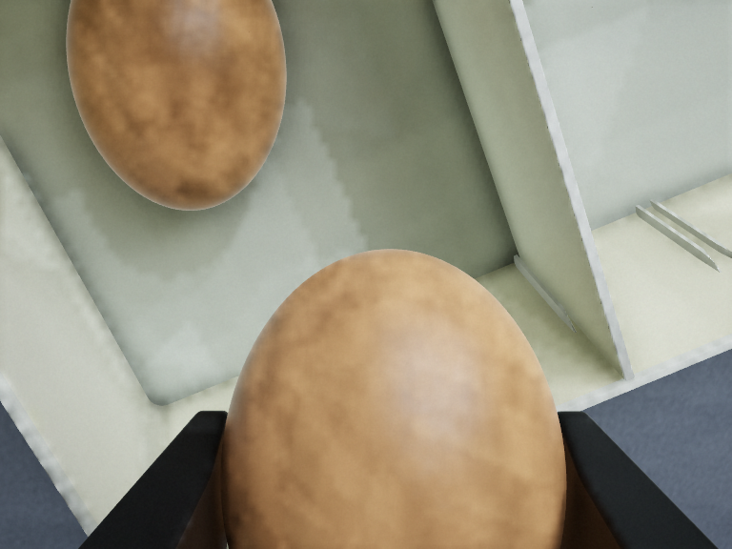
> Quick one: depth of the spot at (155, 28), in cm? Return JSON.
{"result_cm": 15.9}
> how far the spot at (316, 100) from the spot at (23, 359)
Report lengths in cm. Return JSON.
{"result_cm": 9.0}
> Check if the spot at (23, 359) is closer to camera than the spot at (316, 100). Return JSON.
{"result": true}
